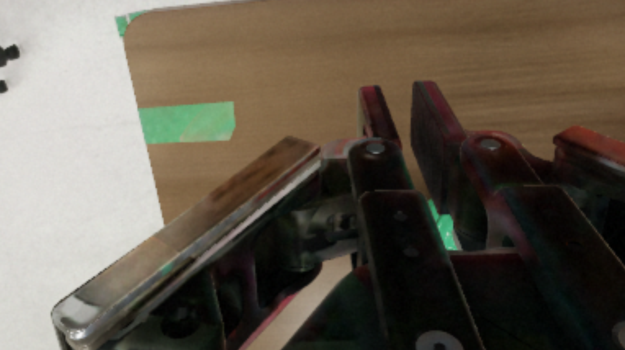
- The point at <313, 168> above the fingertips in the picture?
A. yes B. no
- B
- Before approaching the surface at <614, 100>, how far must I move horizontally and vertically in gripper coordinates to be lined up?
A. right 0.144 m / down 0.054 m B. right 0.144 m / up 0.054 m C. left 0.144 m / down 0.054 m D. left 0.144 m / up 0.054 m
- A
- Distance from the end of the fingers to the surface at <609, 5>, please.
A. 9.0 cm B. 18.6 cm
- B
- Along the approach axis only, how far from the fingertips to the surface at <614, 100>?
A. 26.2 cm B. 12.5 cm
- B
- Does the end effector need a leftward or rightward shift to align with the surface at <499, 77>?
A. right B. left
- A
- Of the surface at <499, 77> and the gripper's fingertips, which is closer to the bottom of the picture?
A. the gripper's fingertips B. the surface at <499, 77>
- A
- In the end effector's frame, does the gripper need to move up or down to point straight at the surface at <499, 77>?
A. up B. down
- B
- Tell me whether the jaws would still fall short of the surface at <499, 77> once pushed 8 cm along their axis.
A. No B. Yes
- B
